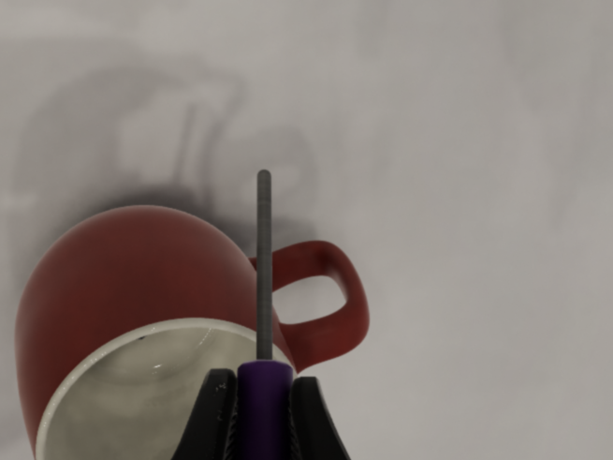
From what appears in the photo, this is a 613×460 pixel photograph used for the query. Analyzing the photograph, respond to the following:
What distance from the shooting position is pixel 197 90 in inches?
9.42

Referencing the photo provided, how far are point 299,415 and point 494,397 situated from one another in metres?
0.279

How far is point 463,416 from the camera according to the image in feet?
1.208

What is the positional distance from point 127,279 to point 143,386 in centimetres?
10.0

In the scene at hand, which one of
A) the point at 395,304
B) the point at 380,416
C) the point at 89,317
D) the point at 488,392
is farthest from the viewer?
the point at 488,392

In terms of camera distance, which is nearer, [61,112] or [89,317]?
[89,317]

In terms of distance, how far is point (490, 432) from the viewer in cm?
38.2

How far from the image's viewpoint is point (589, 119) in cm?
31.6

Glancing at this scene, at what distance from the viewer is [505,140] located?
0.993 ft

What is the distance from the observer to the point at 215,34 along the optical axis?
0.766 ft

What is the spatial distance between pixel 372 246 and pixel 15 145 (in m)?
0.160

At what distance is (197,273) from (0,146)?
0.301ft

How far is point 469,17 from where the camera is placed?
0.270 m

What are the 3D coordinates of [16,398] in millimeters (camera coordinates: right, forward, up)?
(-122, 261, -71)

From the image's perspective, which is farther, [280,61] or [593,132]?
[593,132]

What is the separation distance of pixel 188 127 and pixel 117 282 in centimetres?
8.1

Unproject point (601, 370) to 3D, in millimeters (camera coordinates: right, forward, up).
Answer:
(176, 397, -84)

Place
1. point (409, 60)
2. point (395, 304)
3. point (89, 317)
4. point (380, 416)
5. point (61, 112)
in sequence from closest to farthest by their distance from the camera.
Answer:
1. point (89, 317)
2. point (61, 112)
3. point (409, 60)
4. point (395, 304)
5. point (380, 416)

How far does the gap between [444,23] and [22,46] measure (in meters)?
0.165

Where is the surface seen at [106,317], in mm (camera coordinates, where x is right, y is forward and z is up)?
(-56, 175, -24)

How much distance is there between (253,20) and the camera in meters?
0.237

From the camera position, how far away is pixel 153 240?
0.204m
